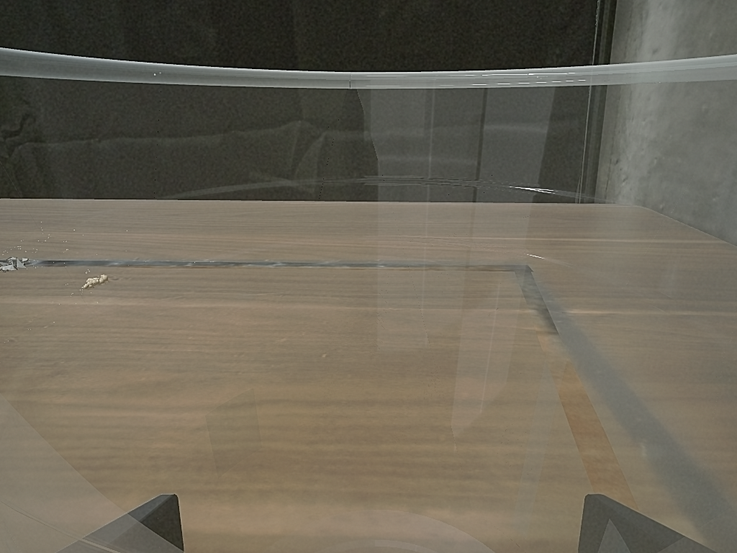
how far apart pixel (450, 14) and pixel (267, 37)
Give it in metres.
about 0.235 m
What's the distance to pixel (246, 15) from the camera position? Give it in metres.
about 0.591 m
distance pixel (246, 15) and pixel (407, 14)
Give it in metres.
about 0.203 m
So how far away from us is pixel (267, 37) in this picture? Give it in metres.
about 0.601 m
Estimate how far pixel (186, 32) lies from pixel (146, 38) in the physical scene. Give it in metres.
about 0.052 m
How far is pixel (186, 32) from me, looking through this camera? Give it in metres.
about 0.595 m
Give the depth of pixel (407, 14) relative to the camera. Give it in metres.
about 0.595 m
